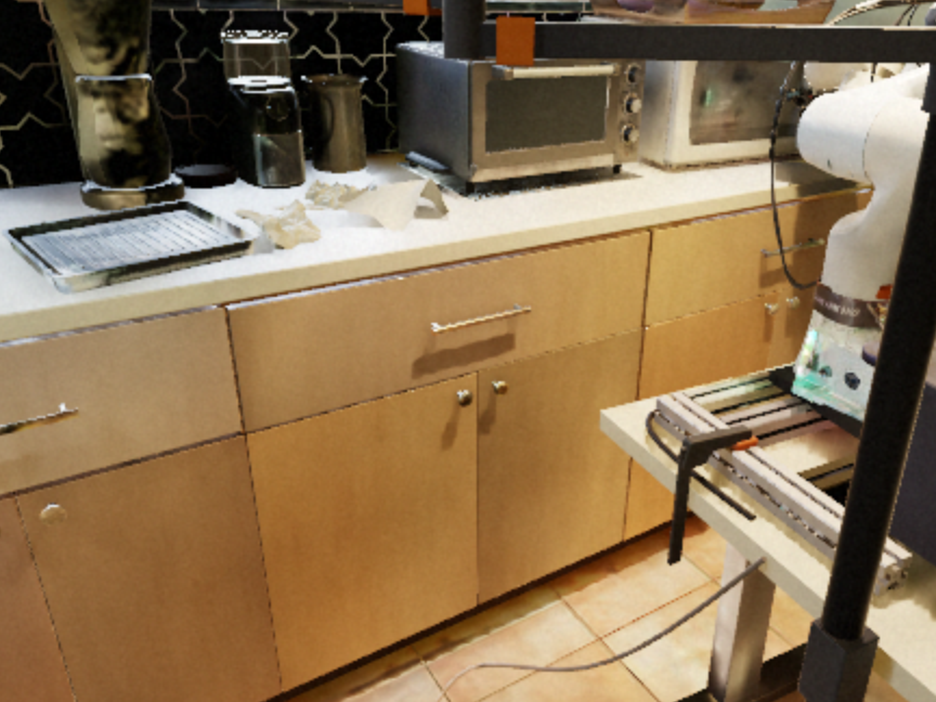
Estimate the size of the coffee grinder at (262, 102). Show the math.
Actual size ≈ 29.7 cm
Endpoints: (256, 30), (270, 188)
Size in the image = sqrt((270 - 256)^2 + (188 - 30)^2) = 159 px
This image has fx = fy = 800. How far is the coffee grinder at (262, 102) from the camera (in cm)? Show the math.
Depth = focal length * actual size / size in the image = 800 * 29.7 / 159 = 149.4 cm
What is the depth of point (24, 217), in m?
1.325
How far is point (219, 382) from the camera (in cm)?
117.2
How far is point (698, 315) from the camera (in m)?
1.738
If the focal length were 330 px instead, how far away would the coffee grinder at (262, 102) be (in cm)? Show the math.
Depth = focal length * actual size / size in the image = 330 * 29.7 / 159 = 61.6 cm
